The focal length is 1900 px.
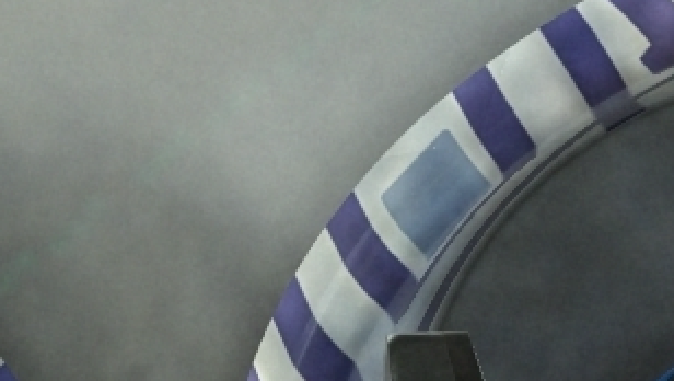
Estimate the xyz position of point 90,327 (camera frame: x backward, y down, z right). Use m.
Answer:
(-0.247, 0.018, -0.032)

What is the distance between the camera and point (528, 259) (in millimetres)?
247

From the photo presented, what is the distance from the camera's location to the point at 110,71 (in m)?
0.236

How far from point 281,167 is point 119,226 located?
22 millimetres

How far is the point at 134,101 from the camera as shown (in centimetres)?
23.8

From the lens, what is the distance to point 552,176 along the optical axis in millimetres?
243

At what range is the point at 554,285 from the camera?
0.248 meters

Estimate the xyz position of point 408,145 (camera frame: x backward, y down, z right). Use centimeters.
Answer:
(-20.8, -0.5, 0.8)

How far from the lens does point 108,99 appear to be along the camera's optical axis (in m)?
0.238

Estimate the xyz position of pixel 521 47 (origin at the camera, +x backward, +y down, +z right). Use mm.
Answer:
(-207, -15, 20)

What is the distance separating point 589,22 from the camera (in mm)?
205

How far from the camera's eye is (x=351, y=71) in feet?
0.785

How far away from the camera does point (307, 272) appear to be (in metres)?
0.210

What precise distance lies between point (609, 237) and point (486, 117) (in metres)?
0.047
